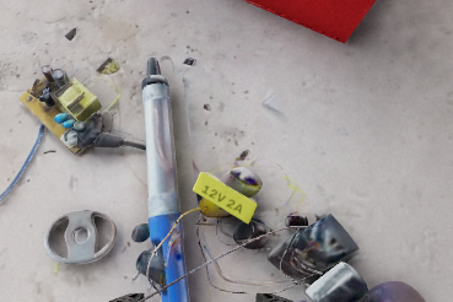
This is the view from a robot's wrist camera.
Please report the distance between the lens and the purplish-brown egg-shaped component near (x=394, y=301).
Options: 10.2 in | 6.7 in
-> 6.7 in
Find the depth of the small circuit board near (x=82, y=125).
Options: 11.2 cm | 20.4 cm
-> 20.4 cm
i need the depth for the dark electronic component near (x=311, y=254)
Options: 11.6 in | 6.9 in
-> 6.9 in
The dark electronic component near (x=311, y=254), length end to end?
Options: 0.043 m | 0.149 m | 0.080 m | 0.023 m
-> 0.043 m
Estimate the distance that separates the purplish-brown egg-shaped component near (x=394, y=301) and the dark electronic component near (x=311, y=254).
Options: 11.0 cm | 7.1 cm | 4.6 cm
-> 4.6 cm
